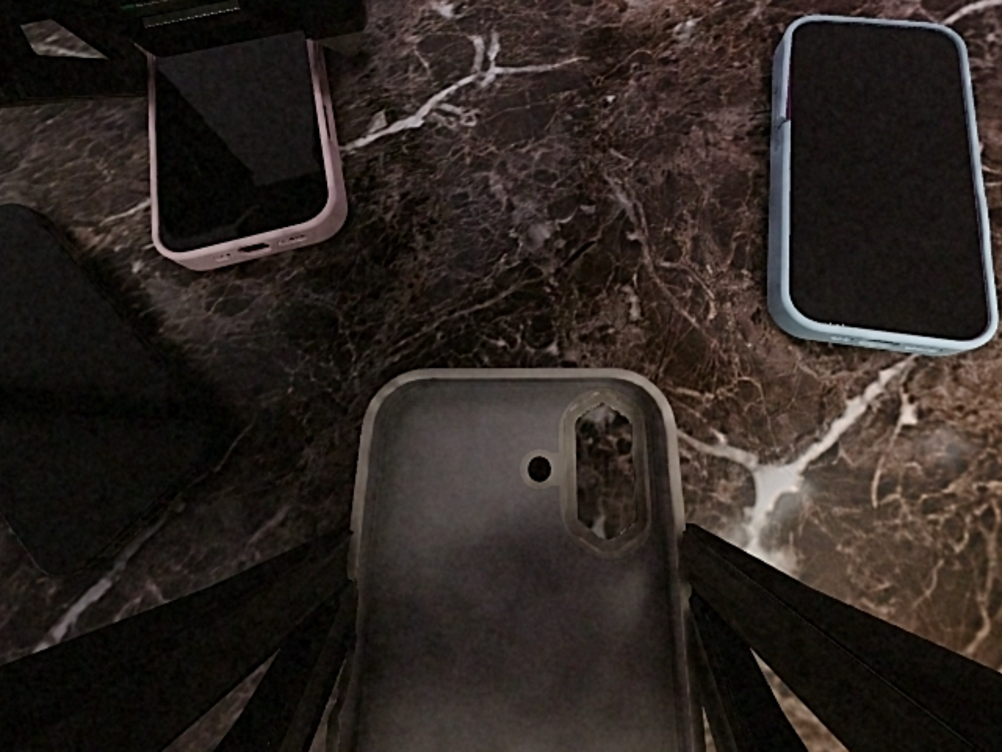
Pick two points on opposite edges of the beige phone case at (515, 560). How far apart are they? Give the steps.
Actual span ≈ 7.5 cm
Opposite edges: (347, 560), (686, 560)
Span in the image = 686 − 347 = 339 px
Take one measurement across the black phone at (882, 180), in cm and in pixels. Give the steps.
Actual span ≈ 7.1 cm
Opposite edges: (789, 182), (973, 179)
Span in the image = √((973 − 789)² + (182 − 179)²) = 184 px
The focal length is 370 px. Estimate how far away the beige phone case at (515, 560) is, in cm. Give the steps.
Depth = focal length × actual span / span in the image = 370 × 7.5 / 339 = 8.2 cm
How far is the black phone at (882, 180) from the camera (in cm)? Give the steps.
Depth = focal length × actual span / span in the image = 370 × 7.1 / 184 = 14.3 cm
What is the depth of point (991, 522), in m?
0.131
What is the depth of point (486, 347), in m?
0.150
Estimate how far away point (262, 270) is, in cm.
16.0
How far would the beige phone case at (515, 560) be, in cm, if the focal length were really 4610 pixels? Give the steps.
Depth = focal length × actual span / span in the image = 4610 × 7.5 / 339 = 102.0 cm
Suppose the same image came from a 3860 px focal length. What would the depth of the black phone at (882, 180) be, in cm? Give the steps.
Depth = focal length × actual span / span in the image = 3860 × 7.1 / 184 = 148.9 cm
